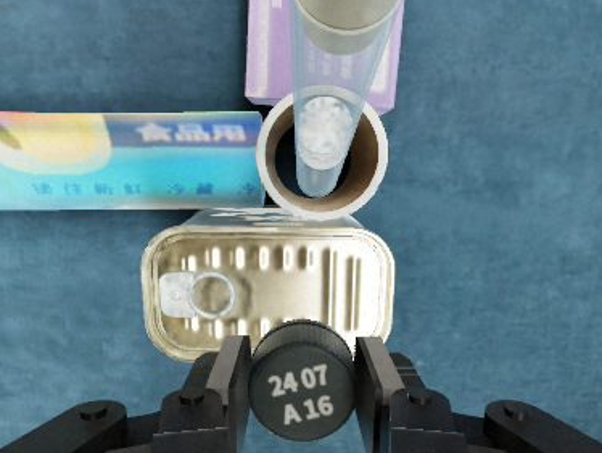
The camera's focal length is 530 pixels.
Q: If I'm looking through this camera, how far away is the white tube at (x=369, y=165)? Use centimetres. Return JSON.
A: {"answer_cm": 22}
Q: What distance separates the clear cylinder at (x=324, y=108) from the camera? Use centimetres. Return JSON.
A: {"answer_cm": 14}
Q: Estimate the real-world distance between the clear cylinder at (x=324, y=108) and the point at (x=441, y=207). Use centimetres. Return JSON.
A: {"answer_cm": 17}
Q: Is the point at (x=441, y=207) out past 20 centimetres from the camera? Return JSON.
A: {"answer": true}
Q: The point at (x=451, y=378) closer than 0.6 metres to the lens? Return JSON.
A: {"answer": true}
